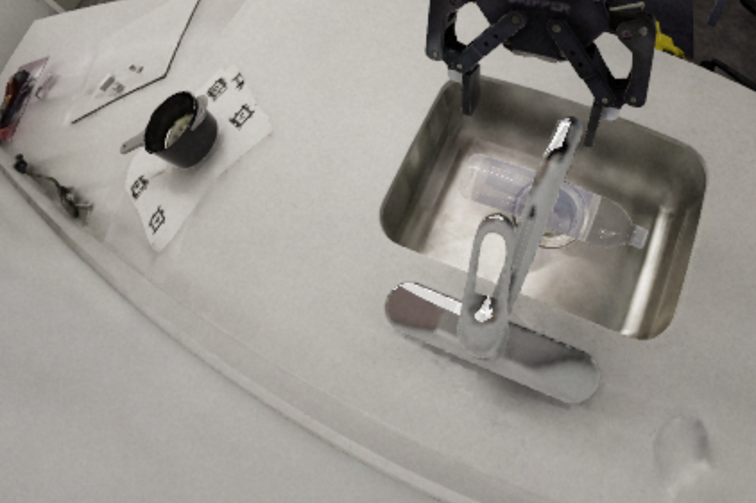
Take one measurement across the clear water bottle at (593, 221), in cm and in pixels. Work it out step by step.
Actual span ≈ 7.1 cm
Edge pixels: (586, 243), (603, 196)
Span in the image = sqrt((603 - 586)^2 + (243 - 196)^2) = 50 px
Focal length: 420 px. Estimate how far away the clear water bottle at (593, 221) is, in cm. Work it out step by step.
Distance from the camera = focal length * actual span / span in the image = 420 * 7.1 / 50 = 59.6 cm
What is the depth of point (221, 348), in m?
0.441
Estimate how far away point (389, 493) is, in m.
0.307
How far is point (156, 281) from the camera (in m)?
0.558
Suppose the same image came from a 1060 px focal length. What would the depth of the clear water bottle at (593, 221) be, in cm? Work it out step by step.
Distance from the camera = focal length * actual span / span in the image = 1060 * 7.1 / 50 = 150.5 cm
